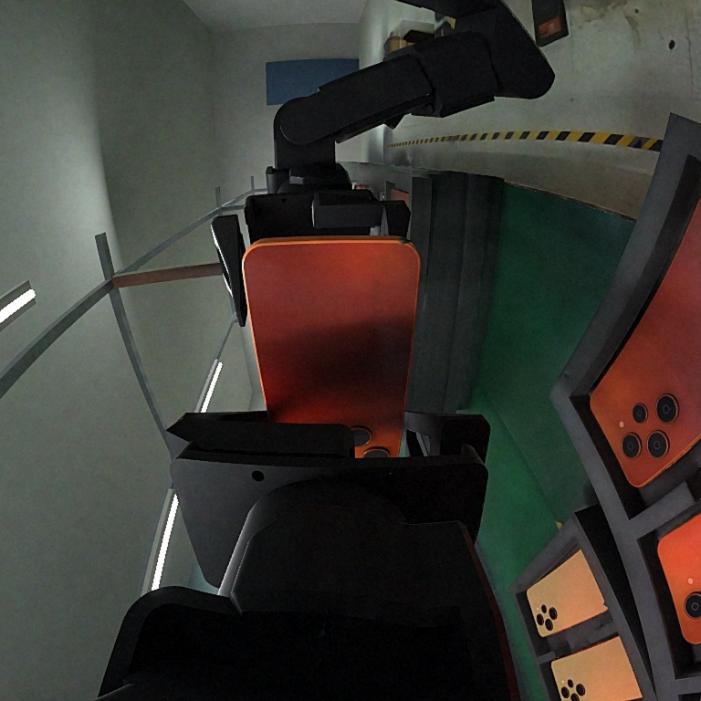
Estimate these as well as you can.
What depth would a depth sensor at the camera report for the phone at [357, 357]? -> 16.9 centimetres.
What depth does the camera see the spot at pixel [661, 494] at? -> 13.8 centimetres.
Tell me how far into the scene the spot at pixel [510, 369] sits, measured from the camera. -> 54.1 centimetres.
distance from the phone at [357, 357] to the spot at pixel [695, 508]? -> 21.7 centimetres.
So how far away from us is the spot at pixel [622, 570] in this picture? -> 20.4 centimetres.
